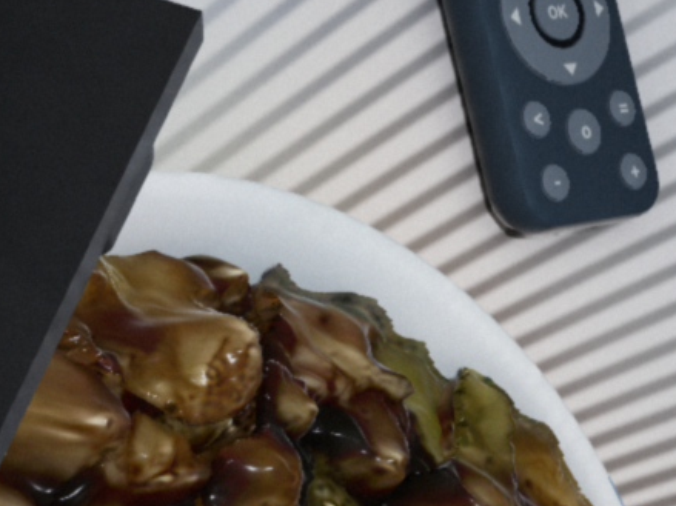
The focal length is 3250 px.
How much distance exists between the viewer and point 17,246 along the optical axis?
362 mm

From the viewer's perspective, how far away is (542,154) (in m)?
0.62

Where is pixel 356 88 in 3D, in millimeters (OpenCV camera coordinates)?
(3, -31, 611)

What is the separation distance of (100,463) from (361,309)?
67 millimetres

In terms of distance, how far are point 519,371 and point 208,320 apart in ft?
0.22

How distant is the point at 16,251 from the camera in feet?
1.19

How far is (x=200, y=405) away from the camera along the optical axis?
479mm

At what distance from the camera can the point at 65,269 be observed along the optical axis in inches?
14.21

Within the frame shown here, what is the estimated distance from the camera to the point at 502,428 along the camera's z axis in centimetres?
51.9

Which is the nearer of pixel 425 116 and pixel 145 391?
pixel 145 391

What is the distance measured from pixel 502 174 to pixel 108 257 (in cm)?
13.9

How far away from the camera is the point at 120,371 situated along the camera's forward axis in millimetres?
474

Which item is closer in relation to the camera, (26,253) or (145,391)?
(26,253)

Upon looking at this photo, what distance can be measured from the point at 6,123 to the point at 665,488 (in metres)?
0.29

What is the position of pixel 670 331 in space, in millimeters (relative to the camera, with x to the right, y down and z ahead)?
(66, 16, 649)

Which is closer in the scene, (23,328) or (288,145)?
(23,328)

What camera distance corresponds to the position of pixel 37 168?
368 millimetres
